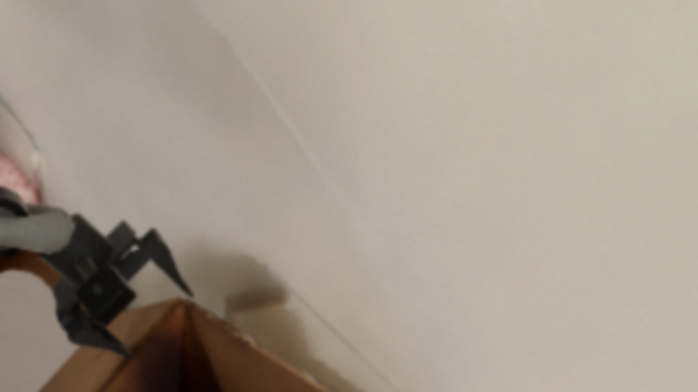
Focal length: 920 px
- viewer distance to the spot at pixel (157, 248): 90 cm
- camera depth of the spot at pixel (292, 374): 98 cm
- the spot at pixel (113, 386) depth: 95 cm
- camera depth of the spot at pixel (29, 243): 84 cm
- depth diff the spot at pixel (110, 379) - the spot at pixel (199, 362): -15 cm
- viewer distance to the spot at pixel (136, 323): 102 cm
